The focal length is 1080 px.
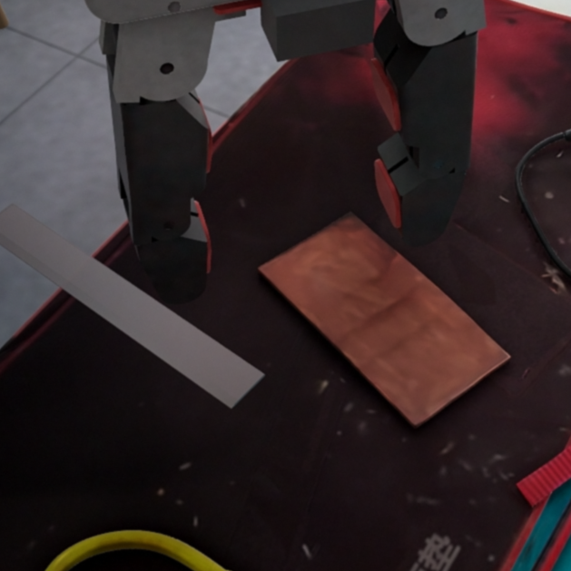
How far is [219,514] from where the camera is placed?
553 millimetres

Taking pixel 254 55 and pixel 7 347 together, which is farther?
pixel 254 55

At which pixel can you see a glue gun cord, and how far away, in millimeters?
(527, 210), 669 millimeters

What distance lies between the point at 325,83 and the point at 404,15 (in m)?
0.299

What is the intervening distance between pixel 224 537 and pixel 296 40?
10.08 inches

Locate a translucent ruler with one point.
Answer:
[170,343]

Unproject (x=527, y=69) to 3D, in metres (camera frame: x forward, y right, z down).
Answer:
(0.761, 0.171, -0.152)

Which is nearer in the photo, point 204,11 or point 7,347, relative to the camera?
point 204,11

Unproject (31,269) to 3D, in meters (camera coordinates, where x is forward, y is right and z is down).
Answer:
(1.652, -0.387, -0.025)

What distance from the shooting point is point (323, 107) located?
741 mm

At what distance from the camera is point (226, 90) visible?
189.8 cm

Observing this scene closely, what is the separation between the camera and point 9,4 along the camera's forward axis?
208.5 centimetres

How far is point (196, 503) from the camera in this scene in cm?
55.6

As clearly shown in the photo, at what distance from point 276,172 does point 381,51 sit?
0.201 meters

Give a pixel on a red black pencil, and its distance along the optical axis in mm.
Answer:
(554,538), 533 mm

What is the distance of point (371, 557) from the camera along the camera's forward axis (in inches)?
21.09

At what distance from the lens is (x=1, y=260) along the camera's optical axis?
5.463 feet

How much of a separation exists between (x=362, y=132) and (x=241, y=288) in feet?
0.507

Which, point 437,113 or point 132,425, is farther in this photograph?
point 132,425

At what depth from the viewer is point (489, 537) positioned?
0.539 metres
